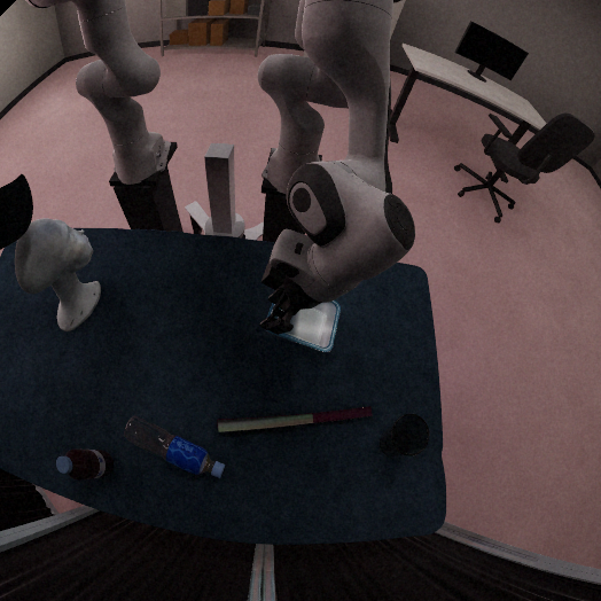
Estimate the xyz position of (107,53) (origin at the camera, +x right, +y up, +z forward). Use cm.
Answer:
(-44.7, 55.9, 45.2)

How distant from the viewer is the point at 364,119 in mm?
397

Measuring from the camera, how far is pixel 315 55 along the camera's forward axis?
300 millimetres

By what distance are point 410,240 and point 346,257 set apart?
81 mm

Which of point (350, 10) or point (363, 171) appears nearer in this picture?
point (350, 10)

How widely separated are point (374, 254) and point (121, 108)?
78.3 cm

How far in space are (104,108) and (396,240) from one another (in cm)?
80.5

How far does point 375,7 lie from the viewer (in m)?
0.237

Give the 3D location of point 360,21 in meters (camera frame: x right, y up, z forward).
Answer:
(0.056, 0.314, 0.245)

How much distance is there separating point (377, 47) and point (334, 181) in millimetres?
183

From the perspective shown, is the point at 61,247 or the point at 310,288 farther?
the point at 61,247

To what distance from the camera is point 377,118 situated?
386 mm

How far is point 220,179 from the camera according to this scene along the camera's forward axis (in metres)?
0.972

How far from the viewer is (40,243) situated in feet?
1.495

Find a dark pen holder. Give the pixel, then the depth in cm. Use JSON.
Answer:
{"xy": [414, 429], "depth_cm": 58.8}

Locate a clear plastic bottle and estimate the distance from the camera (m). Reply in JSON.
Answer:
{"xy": [179, 449], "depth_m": 0.505}

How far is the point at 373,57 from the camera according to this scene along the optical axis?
285 mm

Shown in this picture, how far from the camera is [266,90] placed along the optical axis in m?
0.607

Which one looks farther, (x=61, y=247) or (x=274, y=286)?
(x=61, y=247)
